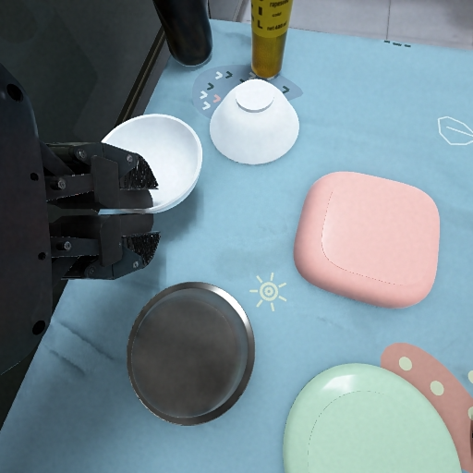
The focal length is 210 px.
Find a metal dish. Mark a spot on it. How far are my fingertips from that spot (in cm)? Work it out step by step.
Where the fingertips would meet: at (147, 210), depth ~ 19.0 cm
Metal dish: at (202, 330), depth ~ 18.7 cm
Ahead = object depth - fingertip depth = 18.7 - 19.0 = -0.3 cm
Right of the fingertips ~ 4.9 cm
Down from the fingertips ~ 10.5 cm
Total distance = sqrt(ahead**2 + right**2 + down**2) = sqrt((-0.3)**2 + 4.9**2 + 10.5**2) = 11.6 cm
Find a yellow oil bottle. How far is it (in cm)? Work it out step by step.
Position in the image: (271, 42)
Edges: (251, 38), (286, 38)
Span in the image = 286 - 251 = 35 px
True span ~ 4.0 cm
Distance from the camera = focal length * true span / span in the image = 210 * 4.0 / 35 = 24.0 cm
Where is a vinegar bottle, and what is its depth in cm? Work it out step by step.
Position in the image: (183, 39)
Edges: (165, 34), (210, 28)
Span in the image = sqrt((210 - 165)**2 + (34 - 28)**2) = 45 px
True span ~ 5.7 cm
Distance from the camera = focal length * true span / span in the image = 210 * 5.7 / 45 = 26.6 cm
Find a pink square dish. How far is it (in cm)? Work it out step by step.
Position in the image: (376, 243)
Edges: (354, 299), (384, 178)
Span in the image = sqrt((384 - 354)**2 + (299 - 178)**2) = 125 px
True span ~ 12.2 cm
Distance from the camera = focal length * true span / span in the image = 210 * 12.2 / 125 = 20.5 cm
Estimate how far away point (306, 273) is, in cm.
20.5
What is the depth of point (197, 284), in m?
0.215
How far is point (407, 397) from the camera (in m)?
0.176
